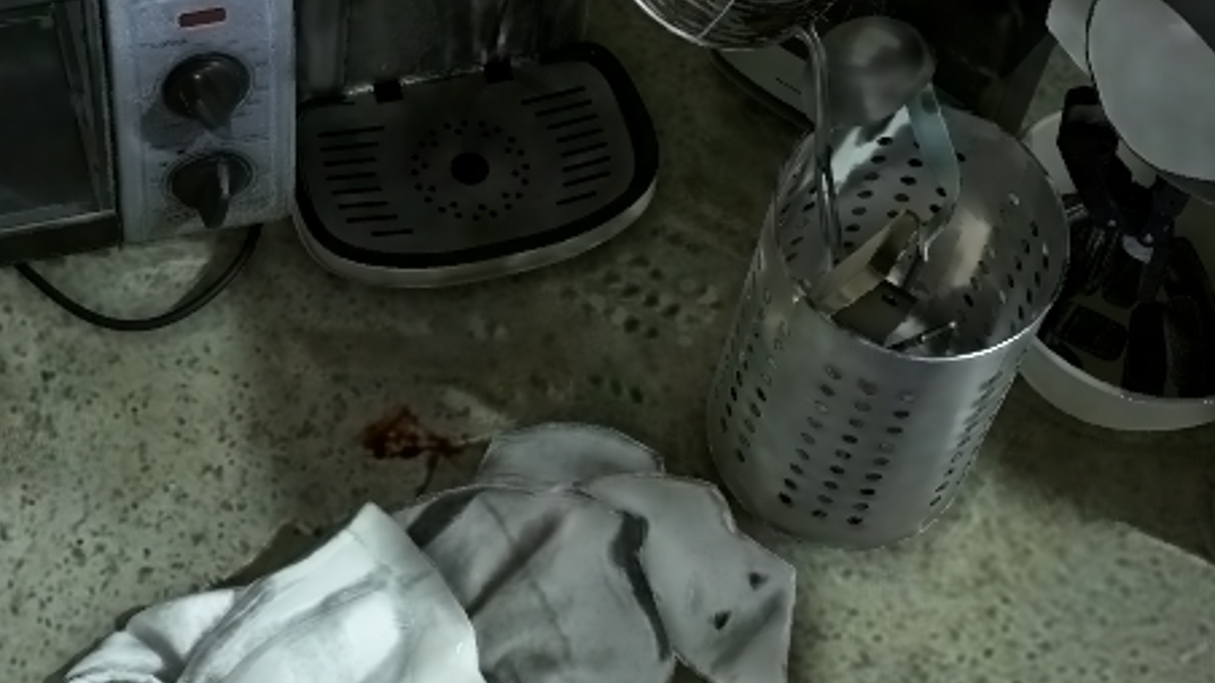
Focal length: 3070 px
Input: At what distance from the camera does the silver utensil holder at (799, 496) appear? Roughly is fine. Use a full sentence.
Output: The depth of the silver utensil holder at (799, 496) is 1.3 m.
